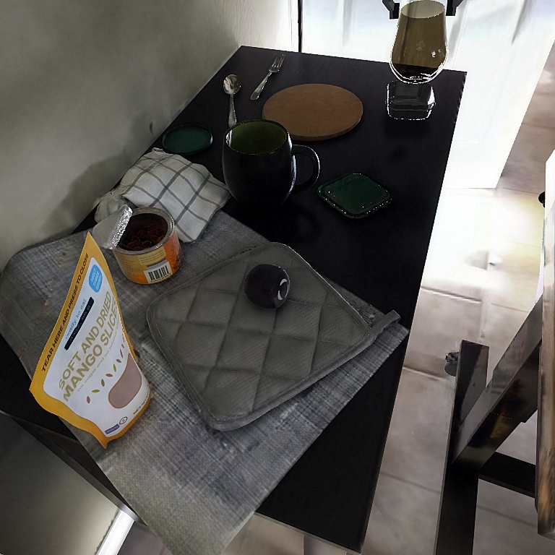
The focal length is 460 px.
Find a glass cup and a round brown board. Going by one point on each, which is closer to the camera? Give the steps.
Glass cup: pixel (421, 45), depth ≈ 70.3 cm
Round brown board: pixel (324, 115), depth ≈ 82.9 cm
Depths: 70.3 < 82.9
Answer: glass cup
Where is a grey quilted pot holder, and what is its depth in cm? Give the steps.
Location: (227, 366)
Opposite edges: (176, 376), (329, 284)
Size in the image = √((329 - 176)² + (376 - 284)²) = 179 px
Real size ≈ 21.6 cm
Distance = focal length · real size / size in the image = 460 · 21.6 / 179 = 55.5 cm
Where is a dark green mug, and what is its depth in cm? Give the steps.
Location: (256, 144)
Opposite edges: (242, 121), (287, 197)
Size in the image = √((287 - 242)² + (197 - 121)²) = 88 px
Real size ≈ 12.3 cm
Distance = focal length · real size / size in the image = 460 · 12.3 / 88 = 64.3 cm
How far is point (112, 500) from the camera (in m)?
0.961
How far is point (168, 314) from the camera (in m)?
0.559
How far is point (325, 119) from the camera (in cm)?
82.1
